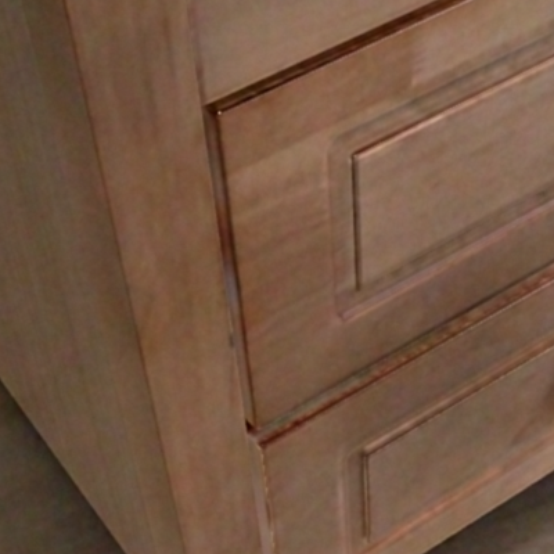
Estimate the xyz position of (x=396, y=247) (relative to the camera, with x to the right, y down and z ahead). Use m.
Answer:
(0.045, -0.011, 0.474)

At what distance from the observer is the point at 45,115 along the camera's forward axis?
40.9cm

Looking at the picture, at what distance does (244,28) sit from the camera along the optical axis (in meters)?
0.372

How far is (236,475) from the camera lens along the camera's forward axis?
1.621 feet

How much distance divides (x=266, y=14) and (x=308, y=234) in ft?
0.303

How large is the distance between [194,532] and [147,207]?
0.168 metres

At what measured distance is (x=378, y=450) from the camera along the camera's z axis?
0.547 metres

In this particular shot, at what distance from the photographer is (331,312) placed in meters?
0.473

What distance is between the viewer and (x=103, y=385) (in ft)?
1.681

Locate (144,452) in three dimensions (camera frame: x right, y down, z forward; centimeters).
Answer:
(-5.1, 6.8, 48.3)

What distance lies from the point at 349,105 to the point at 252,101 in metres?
0.041

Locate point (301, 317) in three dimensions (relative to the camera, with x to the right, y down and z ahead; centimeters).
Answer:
(0.9, 1.5, 46.4)

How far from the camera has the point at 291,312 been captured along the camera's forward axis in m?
0.459

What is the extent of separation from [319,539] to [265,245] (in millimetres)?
183

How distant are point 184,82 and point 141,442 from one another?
0.166 metres

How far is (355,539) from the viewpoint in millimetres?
582

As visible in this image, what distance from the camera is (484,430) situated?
0.590 m
